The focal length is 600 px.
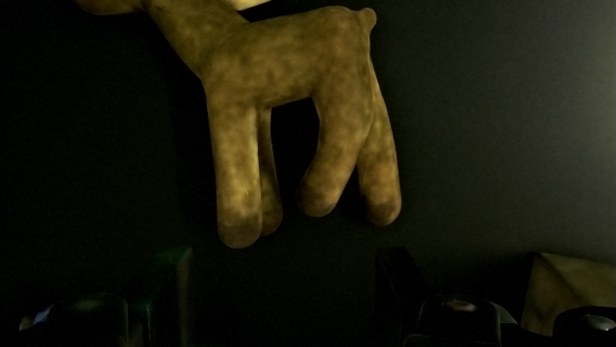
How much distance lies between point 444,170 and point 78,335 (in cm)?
30.2

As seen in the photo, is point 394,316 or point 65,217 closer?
point 394,316

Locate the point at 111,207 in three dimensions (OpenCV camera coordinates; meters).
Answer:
(-0.125, 0.022, 0.382)

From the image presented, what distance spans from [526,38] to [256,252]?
8.06 inches

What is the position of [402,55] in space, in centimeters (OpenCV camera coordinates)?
(5.5, -6.9, 35.1)

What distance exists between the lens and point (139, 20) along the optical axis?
0.362 metres

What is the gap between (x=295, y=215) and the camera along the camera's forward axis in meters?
0.371

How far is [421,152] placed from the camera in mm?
359

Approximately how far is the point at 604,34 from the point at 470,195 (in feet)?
0.385

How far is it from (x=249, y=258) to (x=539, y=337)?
0.297m

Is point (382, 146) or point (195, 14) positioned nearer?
point (195, 14)

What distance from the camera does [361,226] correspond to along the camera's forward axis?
369mm

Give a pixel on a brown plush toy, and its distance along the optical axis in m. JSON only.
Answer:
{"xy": [245, 93], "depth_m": 0.307}

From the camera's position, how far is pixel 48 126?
37.7 centimetres

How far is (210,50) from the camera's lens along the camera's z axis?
307 millimetres

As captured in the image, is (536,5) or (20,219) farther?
(20,219)

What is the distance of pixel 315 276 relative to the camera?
14.81 inches

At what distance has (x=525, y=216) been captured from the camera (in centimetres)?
35.9
